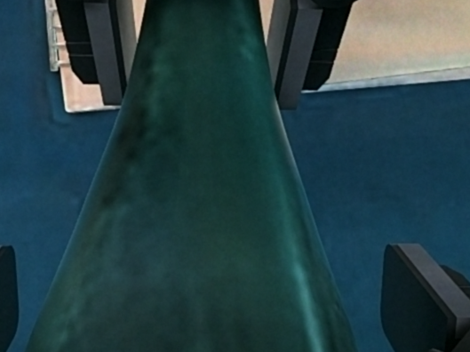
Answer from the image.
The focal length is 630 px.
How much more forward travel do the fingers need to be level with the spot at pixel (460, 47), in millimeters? 199 mm
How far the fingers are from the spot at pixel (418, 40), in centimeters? 23.6 cm
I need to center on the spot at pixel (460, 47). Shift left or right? right
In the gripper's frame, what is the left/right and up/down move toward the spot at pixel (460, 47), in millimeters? right: 142 mm, up: 39 mm
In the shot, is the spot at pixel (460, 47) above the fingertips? yes
